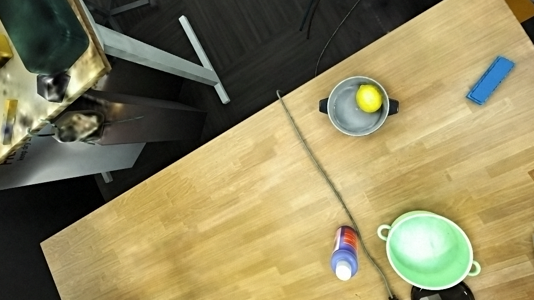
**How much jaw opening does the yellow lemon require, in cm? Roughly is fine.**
5 centimeters

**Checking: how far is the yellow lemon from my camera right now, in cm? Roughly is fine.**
51 centimeters

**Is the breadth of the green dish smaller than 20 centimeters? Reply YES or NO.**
YES

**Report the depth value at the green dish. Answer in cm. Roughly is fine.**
53 centimeters

